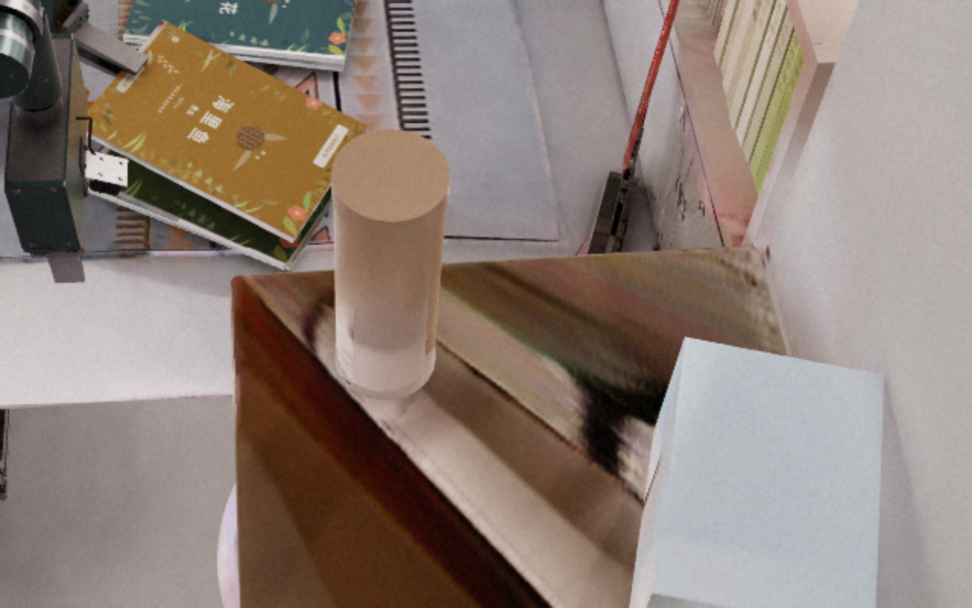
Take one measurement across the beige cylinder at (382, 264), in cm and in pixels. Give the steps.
True span: about 7.0 cm
Edge pixels: (334, 264), (441, 264)
Apparent span = 441 - 334 = 107 px
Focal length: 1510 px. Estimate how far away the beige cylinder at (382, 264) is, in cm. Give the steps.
Depth = focal length * true span / apparent span = 1510 * 7.0 / 107 = 98.8 cm
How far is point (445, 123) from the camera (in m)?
1.556
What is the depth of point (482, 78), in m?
1.595
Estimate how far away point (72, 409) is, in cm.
215.6
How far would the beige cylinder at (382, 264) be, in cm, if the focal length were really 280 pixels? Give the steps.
Depth = focal length * true span / apparent span = 280 * 7.0 / 107 = 18.3 cm
